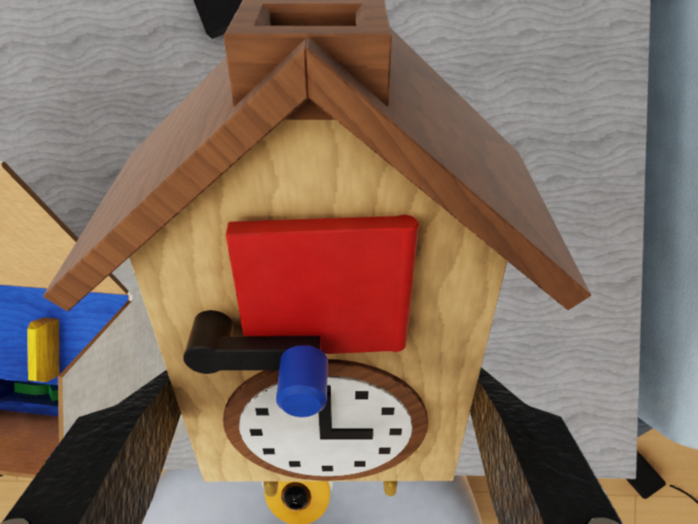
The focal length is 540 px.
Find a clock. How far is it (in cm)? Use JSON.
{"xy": [327, 139], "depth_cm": 8.4}
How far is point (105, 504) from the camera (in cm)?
9.0
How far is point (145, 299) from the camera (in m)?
0.11
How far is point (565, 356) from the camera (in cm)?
41.7
